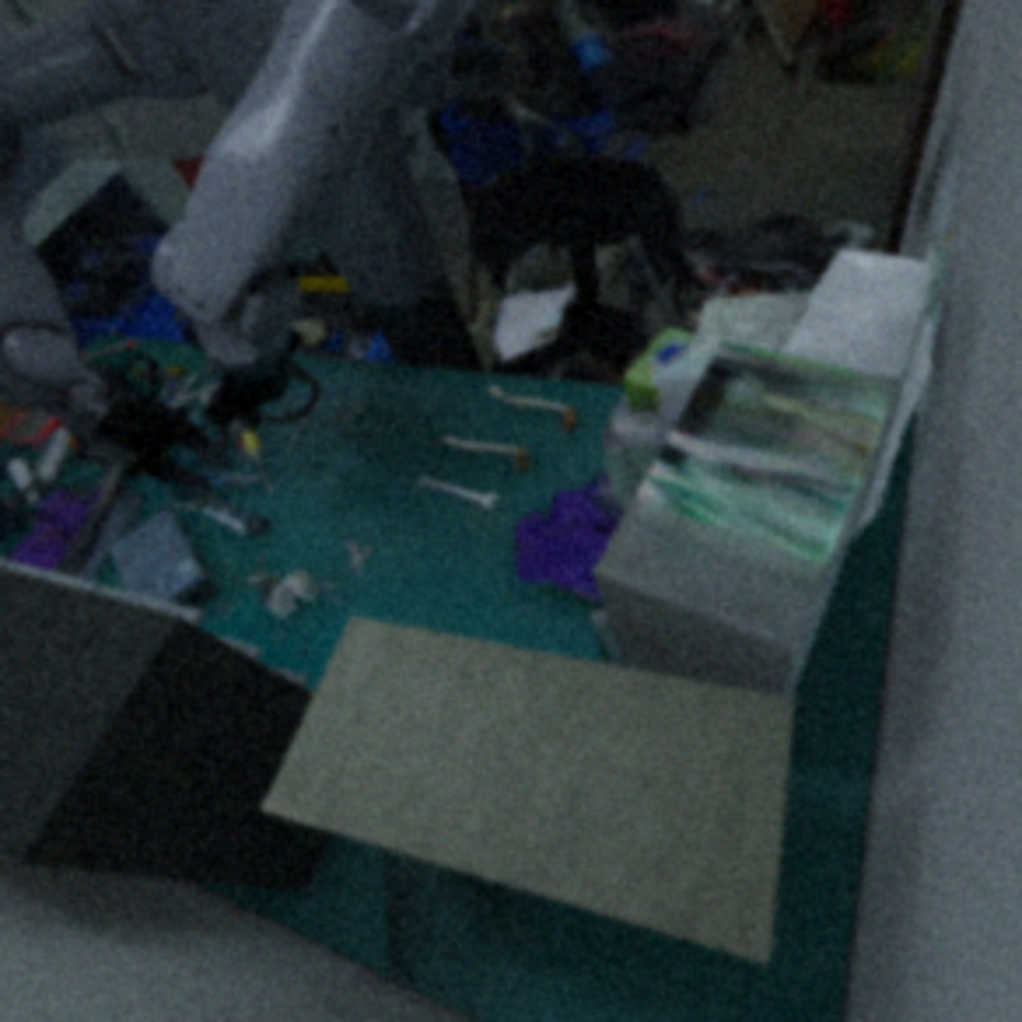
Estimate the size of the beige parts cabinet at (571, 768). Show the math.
Physical span ≈ 32.0 cm
Opposite edges: (315, 691), (783, 832)
Apparent span = √((783 − 315)² + (832 − 691)²) = 489 px
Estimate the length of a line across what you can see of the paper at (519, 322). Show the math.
Physical span ≈ 18.6 cm
Opposite edges: (494, 331), (566, 307)
Apparent span = √((566 − 494)² + (331 − 307)²) = 76 px
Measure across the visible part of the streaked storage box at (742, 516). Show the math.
Physical span ≈ 15.2 cm
Opposite edges: (642, 483), (846, 551)
Apparent span = √((846 − 642)² + (551 − 483)²) = 215 px
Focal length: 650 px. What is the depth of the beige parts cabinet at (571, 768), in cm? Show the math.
Distance from the camera = focal length × physical span ÷ apparent span = 650 × 32.0 ÷ 489 = 42.5 cm
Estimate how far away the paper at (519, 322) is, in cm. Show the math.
Distance from the camera = focal length × physical span ÷ apparent span = 650 × 18.6 ÷ 76 = 159.1 cm
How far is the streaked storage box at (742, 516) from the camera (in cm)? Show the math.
Distance from the camera = focal length × physical span ÷ apparent span = 650 × 15.2 ÷ 215 = 46.0 cm
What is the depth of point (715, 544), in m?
0.43
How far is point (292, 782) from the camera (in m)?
0.43
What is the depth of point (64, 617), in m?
0.50
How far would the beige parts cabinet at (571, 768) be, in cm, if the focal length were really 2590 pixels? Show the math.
Distance from the camera = focal length × physical span ÷ apparent span = 2590 × 32.0 ÷ 489 = 169.5 cm
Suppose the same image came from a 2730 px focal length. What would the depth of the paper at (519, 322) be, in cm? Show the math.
Distance from the camera = focal length × physical span ÷ apparent span = 2730 × 18.6 ÷ 76 = 668.1 cm
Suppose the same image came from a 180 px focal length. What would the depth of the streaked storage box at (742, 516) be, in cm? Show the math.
Distance from the camera = focal length × physical span ÷ apparent span = 180 × 15.2 ÷ 215 = 12.7 cm
